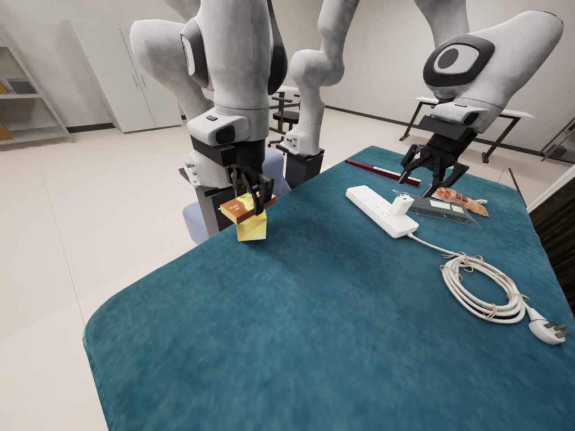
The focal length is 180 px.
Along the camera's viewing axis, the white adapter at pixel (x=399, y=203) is 20.4 in out.
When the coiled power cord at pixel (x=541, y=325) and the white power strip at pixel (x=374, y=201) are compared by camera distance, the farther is the white power strip.
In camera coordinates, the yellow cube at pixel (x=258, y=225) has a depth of 16.8 in.
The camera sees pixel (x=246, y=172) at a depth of 13.9 in.
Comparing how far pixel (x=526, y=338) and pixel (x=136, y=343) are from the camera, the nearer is pixel (x=136, y=343).
